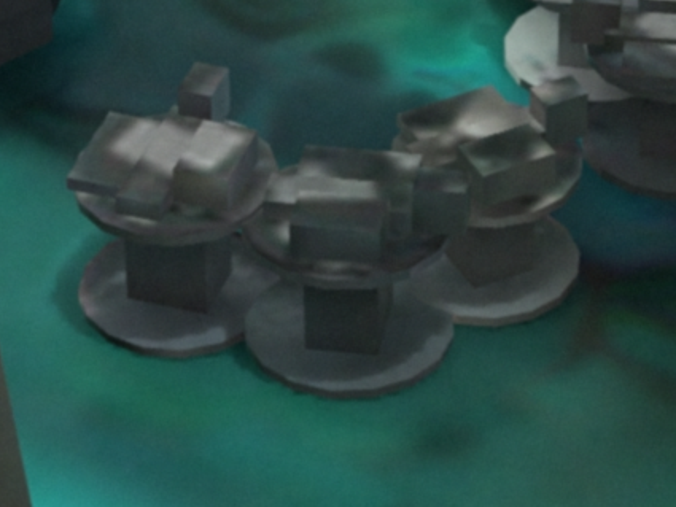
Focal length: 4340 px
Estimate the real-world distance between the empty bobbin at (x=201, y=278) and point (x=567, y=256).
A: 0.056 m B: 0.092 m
A
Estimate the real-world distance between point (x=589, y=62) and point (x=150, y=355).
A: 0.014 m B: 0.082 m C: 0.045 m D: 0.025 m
B
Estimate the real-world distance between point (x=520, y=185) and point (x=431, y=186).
0.019 m.
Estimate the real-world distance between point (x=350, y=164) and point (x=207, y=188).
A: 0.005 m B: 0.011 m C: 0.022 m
C
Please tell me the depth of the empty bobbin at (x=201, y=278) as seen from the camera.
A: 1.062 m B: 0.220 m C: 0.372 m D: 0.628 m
D
